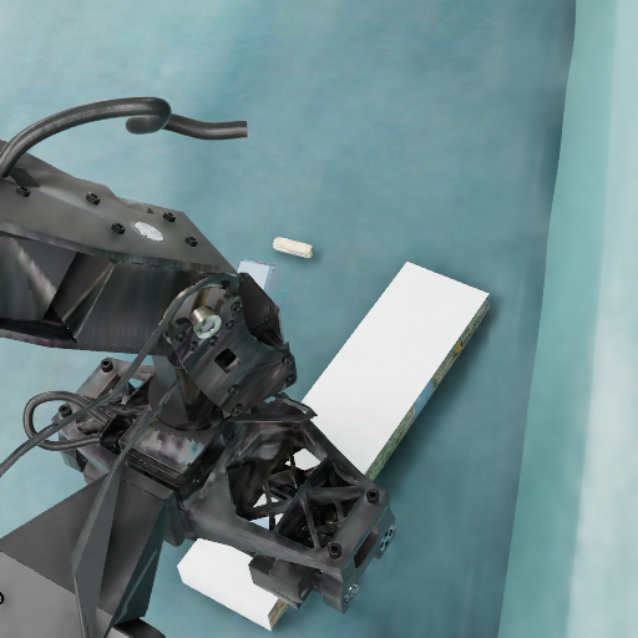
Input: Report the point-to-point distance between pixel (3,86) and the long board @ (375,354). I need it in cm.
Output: 37.1
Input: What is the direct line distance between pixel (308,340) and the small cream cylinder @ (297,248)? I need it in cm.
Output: 6.6
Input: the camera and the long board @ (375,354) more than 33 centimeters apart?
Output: Yep.
